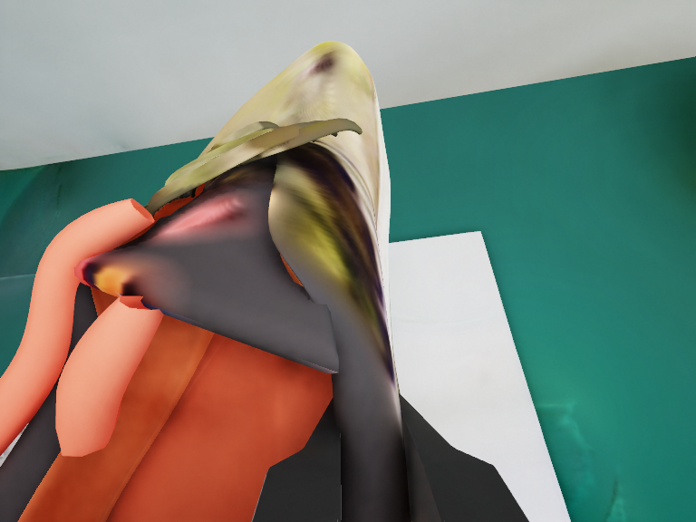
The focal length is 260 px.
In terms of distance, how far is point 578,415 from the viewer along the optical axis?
214 mm

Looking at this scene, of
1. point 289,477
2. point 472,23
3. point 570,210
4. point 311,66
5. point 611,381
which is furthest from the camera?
point 472,23

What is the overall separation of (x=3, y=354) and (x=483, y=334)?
1.902 feet

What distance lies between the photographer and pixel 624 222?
26.9 centimetres

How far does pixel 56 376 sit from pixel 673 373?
0.375 meters

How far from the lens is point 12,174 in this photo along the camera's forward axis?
1.665ft

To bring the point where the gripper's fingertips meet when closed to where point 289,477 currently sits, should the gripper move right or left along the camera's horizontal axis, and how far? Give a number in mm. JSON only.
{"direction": "left", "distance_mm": 16}

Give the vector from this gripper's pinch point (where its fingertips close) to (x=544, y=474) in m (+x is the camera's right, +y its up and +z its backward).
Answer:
(0.141, -0.118, -0.116)

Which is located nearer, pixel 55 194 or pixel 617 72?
pixel 617 72

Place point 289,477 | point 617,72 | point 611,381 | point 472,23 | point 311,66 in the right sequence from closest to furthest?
1. point 289,477
2. point 311,66
3. point 611,381
4. point 617,72
5. point 472,23

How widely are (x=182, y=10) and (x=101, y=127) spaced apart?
1.229 feet

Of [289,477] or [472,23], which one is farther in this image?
[472,23]

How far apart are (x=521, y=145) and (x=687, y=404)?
0.288m

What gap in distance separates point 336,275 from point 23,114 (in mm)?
942

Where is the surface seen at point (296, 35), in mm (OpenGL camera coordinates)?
(-87, 382, -448)

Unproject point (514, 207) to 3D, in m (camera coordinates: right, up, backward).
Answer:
(0.187, 0.060, -0.297)

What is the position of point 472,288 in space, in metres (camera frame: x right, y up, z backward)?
(0.124, -0.028, -0.263)

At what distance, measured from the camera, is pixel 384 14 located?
1.381 feet

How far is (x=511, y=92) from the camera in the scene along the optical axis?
1.203 feet

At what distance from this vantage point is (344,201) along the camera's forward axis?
0.275 feet

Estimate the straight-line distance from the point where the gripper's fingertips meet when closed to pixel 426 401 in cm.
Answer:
18.1

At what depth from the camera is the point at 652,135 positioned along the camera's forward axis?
303 mm

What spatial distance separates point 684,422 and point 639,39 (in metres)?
0.612

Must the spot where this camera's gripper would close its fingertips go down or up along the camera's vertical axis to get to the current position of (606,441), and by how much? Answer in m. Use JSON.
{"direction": "down", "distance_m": 0.098}

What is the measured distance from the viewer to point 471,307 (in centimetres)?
25.6

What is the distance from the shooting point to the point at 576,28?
0.438m

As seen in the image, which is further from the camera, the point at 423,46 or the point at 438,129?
the point at 423,46
